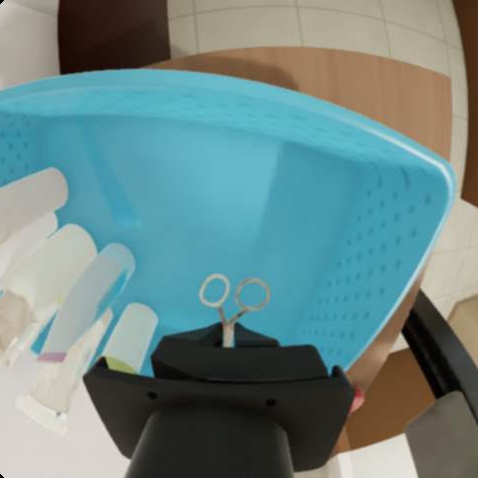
Prompt: Which one's closer to my fingers, the spot at (69,214) or the spot at (178,230)?
Response: The spot at (178,230)

Prompt: I need to line up with the spot at (132,259). How far sideways in millimetres?
Response: 80 mm to the left

Prompt: Should the arm shift up or down, in the image from its camera, to be aimed at the spot at (132,259)?
Response: Up

Prompt: What is the projected distance from the fingertips to the spot at (132,259) along the approach direction in millimetres?
Response: 15 mm

